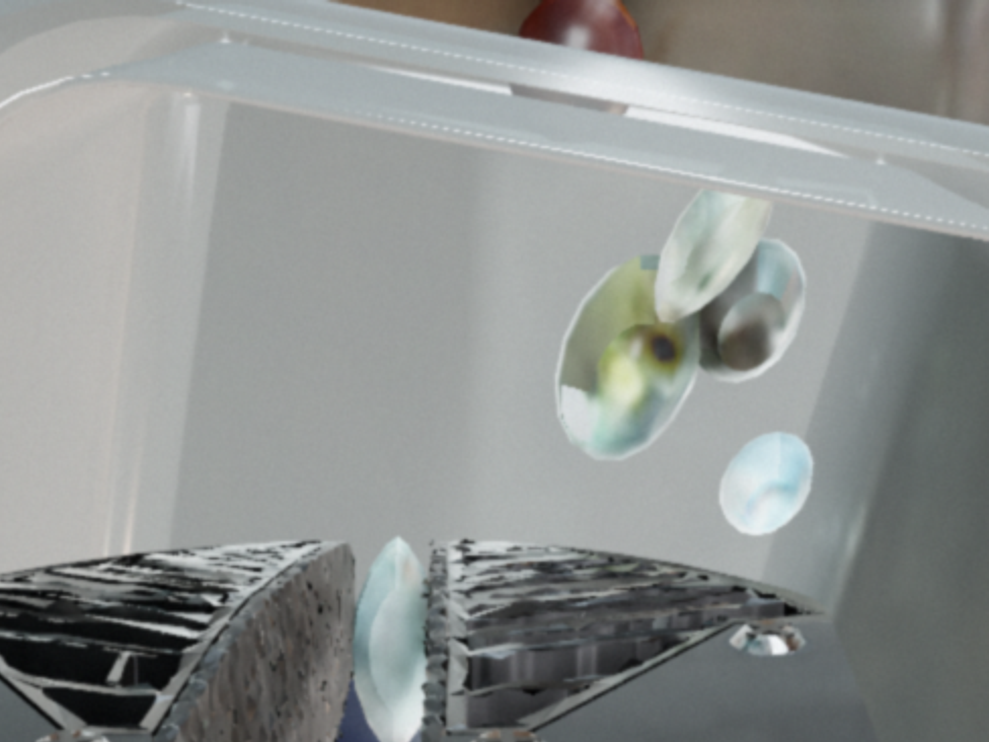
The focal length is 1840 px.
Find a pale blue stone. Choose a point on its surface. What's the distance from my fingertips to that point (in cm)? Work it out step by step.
Where the fingertips would meet: at (397, 595), depth ≈ 17.0 cm
Pale blue stone: at (758, 493), depth ≈ 20.3 cm
Ahead = object depth − fingertip depth = 20.3 − 17.0 = 3.3 cm
Right of the fingertips ≈ 3.7 cm
Down from the fingertips ≈ -0.8 cm
Straight-line distance = √(ahead² + right² + down²) = √(3.3² + 3.7² + (-0.8)²) = 5.0 cm
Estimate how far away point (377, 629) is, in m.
0.17
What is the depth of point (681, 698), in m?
0.11
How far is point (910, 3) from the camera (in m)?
0.19
